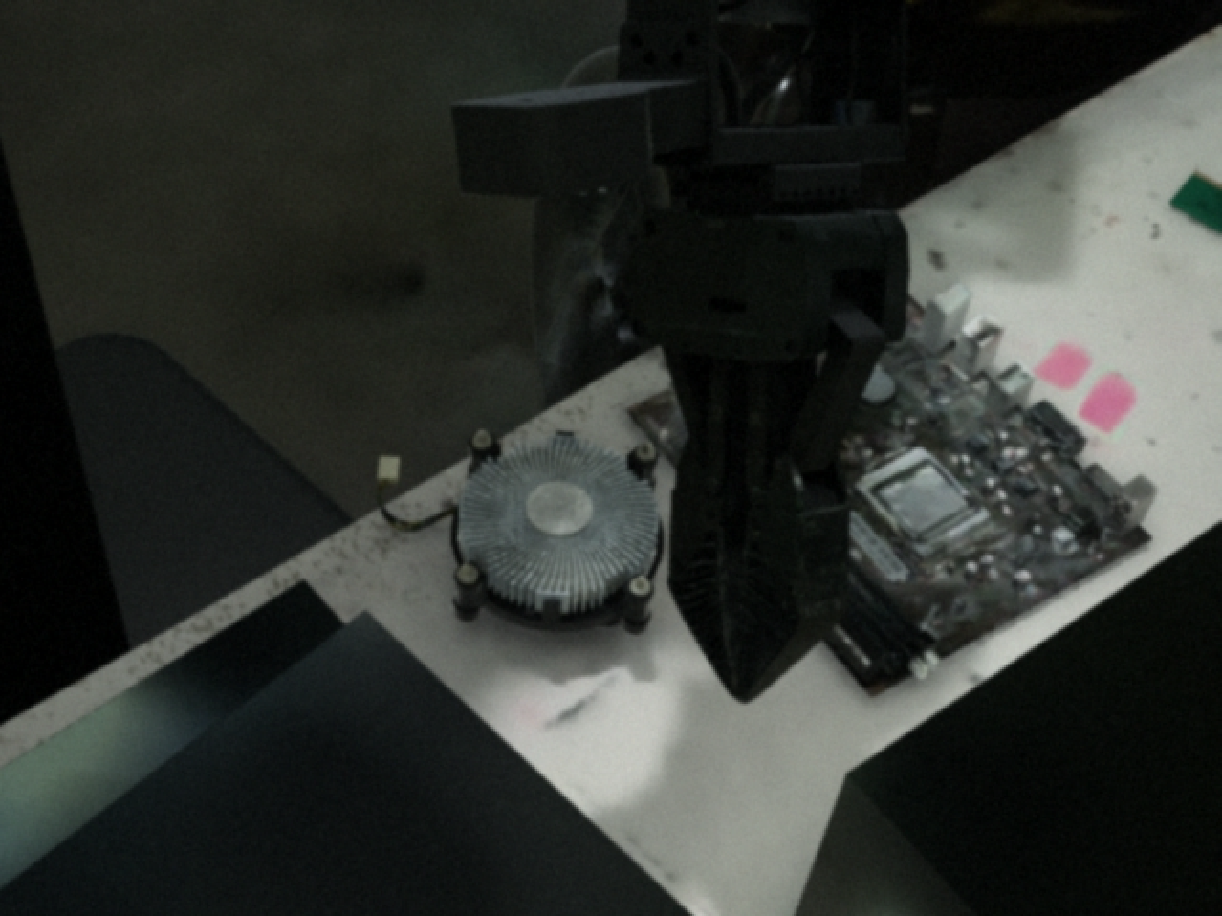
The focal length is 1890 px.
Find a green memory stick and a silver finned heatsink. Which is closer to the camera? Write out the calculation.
Green memory stick: pixel (1209, 194), depth ≈ 101.4 cm
Silver finned heatsink: pixel (553, 515), depth ≈ 82.2 cm
Comparison: 82.2 < 101.4
Closer to the camera: silver finned heatsink
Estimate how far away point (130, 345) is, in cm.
154.0
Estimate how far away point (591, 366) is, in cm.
159.8
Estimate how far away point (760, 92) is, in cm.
68.1
